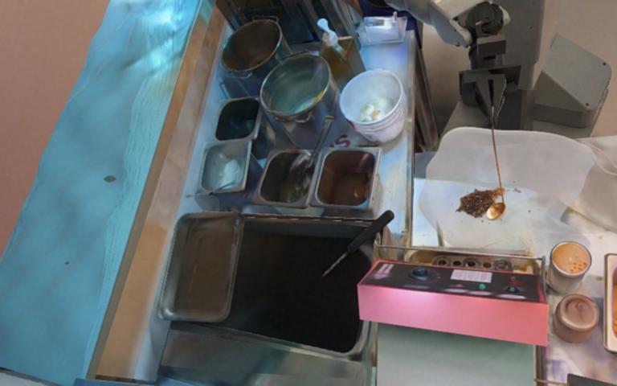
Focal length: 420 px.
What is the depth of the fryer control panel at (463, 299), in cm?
54.6
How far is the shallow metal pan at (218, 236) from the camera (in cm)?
106.5
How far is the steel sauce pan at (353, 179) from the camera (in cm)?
113.3
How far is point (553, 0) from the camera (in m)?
1.065
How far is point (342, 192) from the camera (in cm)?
115.0
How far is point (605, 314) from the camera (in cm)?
73.2
